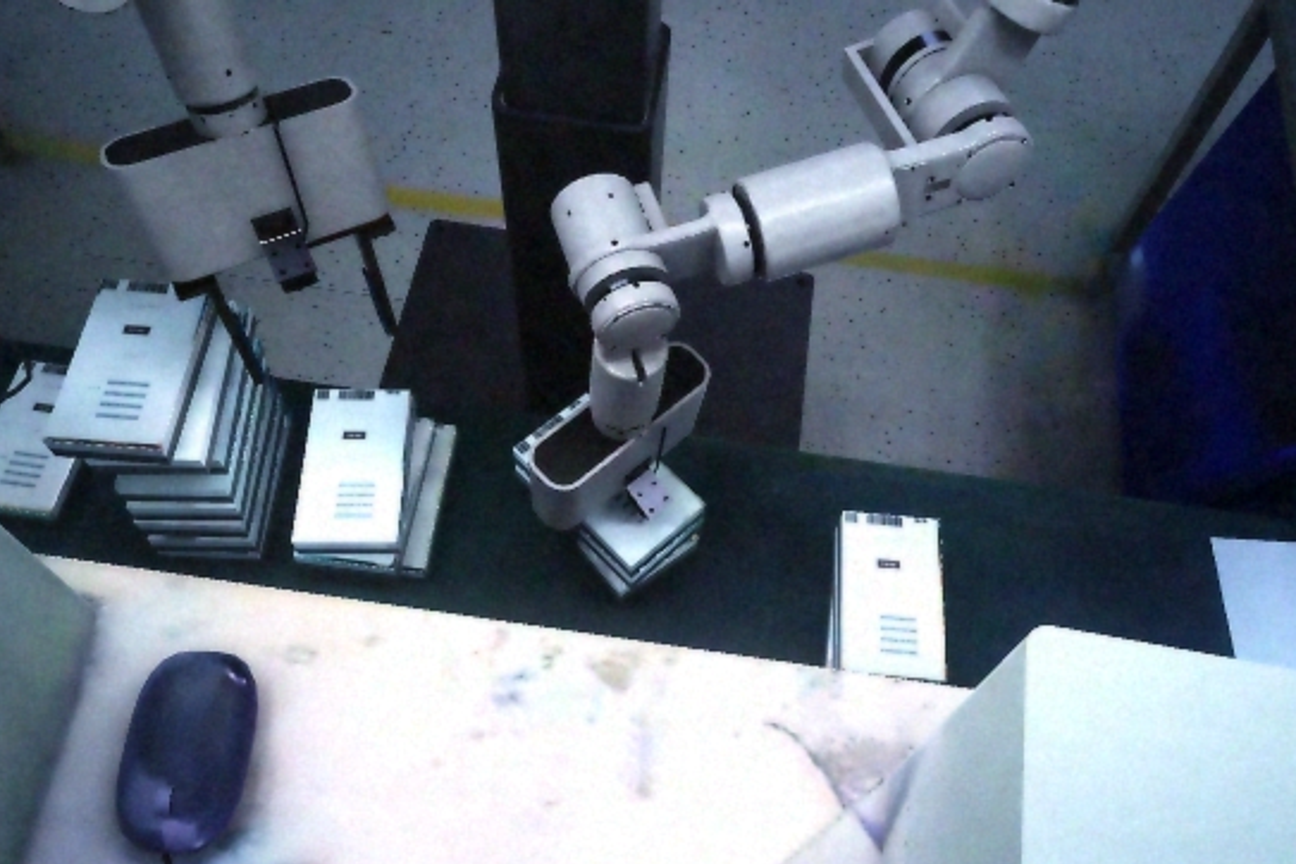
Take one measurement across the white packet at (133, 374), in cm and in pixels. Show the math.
Real size ≈ 9.3 cm
Opposite edges: (74, 355), (193, 395)
Size in pixels = sqrt((193 - 74)^2 + (395 - 355)^2) = 126 px
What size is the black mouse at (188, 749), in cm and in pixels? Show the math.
Real size ≈ 9.0 cm
Opposite edges: (162, 854), (213, 651)
Size in pixels = sqrt((213 - 162)^2 + (854 - 651)^2) = 209 px
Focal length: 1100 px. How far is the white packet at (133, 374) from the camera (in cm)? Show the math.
Depth = focal length * real size / size in pixels = 1100 * 9.3 / 126 = 81.2 cm
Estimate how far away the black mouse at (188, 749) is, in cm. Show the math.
Depth = focal length * real size / size in pixels = 1100 * 9.0 / 209 = 47.4 cm
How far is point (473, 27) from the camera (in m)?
2.217
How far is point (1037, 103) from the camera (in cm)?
223.3
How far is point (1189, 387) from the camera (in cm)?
165.8
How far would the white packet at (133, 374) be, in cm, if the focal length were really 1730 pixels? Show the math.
Depth = focal length * real size / size in pixels = 1730 * 9.3 / 126 = 127.7 cm
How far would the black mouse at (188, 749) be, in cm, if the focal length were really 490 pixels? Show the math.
Depth = focal length * real size / size in pixels = 490 * 9.0 / 209 = 21.1 cm
